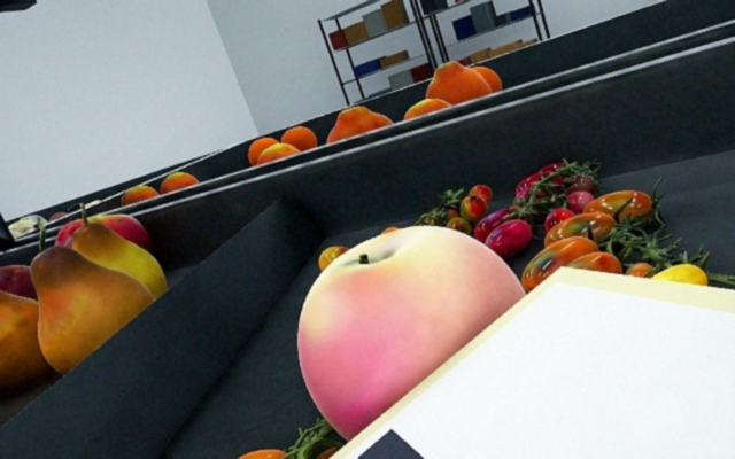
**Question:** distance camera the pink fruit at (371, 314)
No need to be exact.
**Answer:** 19 cm

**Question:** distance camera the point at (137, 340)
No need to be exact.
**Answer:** 32 cm

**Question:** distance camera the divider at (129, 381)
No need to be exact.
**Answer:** 30 cm

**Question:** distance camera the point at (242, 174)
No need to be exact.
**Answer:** 74 cm

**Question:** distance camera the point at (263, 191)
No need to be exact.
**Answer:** 60 cm

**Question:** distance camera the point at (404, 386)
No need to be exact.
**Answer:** 18 cm

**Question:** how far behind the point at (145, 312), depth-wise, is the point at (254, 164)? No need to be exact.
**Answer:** 103 cm

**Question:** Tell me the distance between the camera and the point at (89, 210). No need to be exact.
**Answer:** 118 cm

